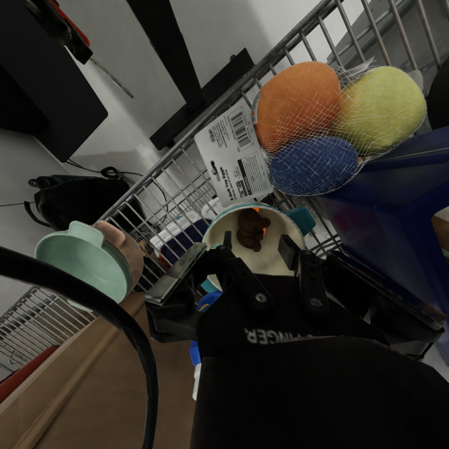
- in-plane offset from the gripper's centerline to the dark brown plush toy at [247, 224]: left by 8 millimeters / up by 12 millimeters
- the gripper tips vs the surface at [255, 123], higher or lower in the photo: lower
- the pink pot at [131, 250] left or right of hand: left
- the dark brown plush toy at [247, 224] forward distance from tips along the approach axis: 18 millimeters
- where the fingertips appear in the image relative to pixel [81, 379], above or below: above
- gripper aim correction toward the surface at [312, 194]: right by 63 millimeters / up by 51 millimeters
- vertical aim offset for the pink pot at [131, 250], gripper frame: down by 27 millimeters
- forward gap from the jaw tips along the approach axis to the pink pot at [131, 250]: 13 millimeters
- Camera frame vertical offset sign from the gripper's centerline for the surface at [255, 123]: up
